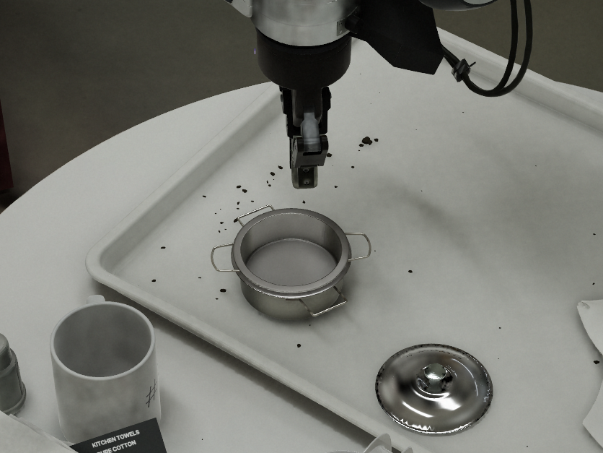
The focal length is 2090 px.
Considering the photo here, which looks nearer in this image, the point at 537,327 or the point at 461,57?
the point at 537,327

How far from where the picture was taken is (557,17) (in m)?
3.164

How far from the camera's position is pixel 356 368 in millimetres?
1723

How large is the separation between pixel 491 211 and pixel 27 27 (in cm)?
144.2

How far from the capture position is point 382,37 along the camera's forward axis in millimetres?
1610

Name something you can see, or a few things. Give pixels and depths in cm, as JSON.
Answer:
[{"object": "pot lid", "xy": [458, 392], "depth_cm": 168.9}, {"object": "metal pot", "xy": [295, 244], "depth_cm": 180.5}, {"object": "small grey shaker", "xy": [4, 388], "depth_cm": 167.2}]

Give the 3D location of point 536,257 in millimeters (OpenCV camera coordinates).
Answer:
(204, 27, 1813)

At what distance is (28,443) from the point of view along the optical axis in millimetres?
1574

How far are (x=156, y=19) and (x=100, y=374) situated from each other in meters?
1.514

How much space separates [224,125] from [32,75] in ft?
3.874

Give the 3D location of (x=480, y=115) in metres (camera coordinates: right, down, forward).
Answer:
(0.167, -0.103, 1.940)

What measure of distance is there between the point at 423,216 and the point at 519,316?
14.2cm

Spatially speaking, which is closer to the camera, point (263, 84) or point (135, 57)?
point (263, 84)

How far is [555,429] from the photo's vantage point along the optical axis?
5.505 ft

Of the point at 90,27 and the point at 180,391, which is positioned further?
the point at 90,27

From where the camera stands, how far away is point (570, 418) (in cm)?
168.6

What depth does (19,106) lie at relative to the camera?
302.0 centimetres

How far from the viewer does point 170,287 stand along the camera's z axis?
1787mm
